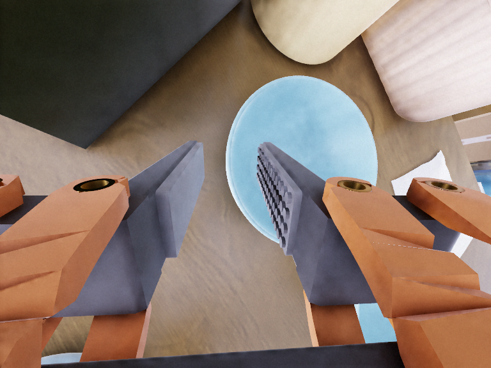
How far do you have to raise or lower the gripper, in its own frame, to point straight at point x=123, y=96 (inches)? In tool coordinates, the vertical delta from the gripper's pointing axis to point x=123, y=96 is 1.4in up.
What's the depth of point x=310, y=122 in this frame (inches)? The camera is separated from point x=310, y=122 by 8.2in.
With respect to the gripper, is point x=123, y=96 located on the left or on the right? Point x=123, y=96 is positioned to the gripper's left.
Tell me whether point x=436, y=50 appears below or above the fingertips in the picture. Point x=436, y=50 appears above the fingertips in the picture.
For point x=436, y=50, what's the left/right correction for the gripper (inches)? The horizontal offset in the image from the tool tip to point x=436, y=50 is 8.6in right.
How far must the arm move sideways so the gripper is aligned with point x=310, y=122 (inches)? The sideways correction needed to align the end effector with point x=310, y=122 is 3.4in right.
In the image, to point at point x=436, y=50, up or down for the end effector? Aiming the end effector at point x=436, y=50 requires, in the camera image, a move up.
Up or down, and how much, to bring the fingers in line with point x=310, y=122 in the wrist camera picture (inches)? In the end effector frame, the vertical misalignment between the approach axis and point x=310, y=122 is 0.4in up.
